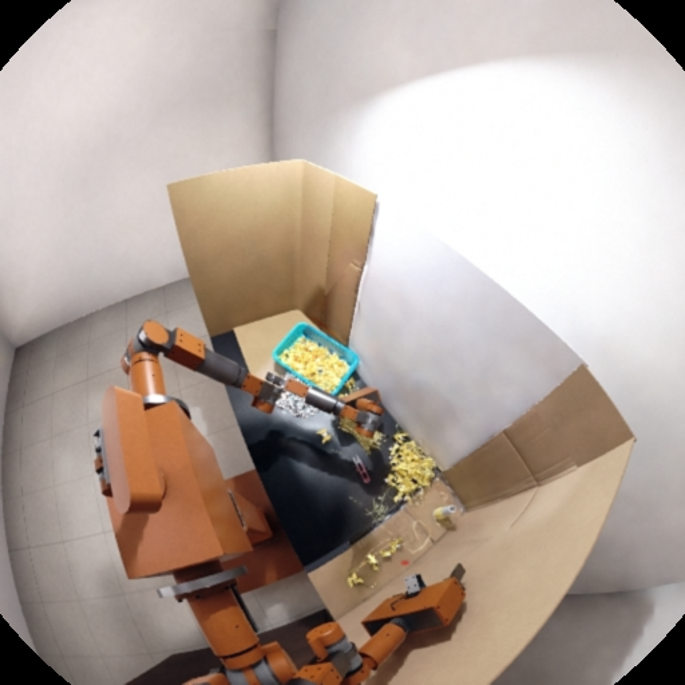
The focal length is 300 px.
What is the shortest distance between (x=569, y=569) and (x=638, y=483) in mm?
557

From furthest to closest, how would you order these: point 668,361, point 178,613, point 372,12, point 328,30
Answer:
point 178,613 > point 328,30 > point 372,12 > point 668,361

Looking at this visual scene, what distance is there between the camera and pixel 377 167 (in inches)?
42.62

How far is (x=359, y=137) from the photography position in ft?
3.606

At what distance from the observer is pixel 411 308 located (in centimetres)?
79.2

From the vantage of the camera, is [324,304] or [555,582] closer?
[555,582]

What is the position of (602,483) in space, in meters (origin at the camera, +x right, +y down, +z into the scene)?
(0.436, 0.236, 0.330)

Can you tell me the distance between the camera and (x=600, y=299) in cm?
51.7

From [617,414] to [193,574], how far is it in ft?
2.497

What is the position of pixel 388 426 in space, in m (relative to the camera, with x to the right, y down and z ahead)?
(0.174, 0.315, 1.096)

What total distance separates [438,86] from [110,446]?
1.134 m

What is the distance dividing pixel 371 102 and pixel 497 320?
39.71 inches

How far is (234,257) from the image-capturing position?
1.023 meters

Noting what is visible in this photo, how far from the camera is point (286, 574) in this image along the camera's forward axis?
106.8 centimetres

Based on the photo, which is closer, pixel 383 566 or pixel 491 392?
pixel 491 392

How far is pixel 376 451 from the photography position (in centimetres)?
102.9

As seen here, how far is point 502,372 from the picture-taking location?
61.6cm
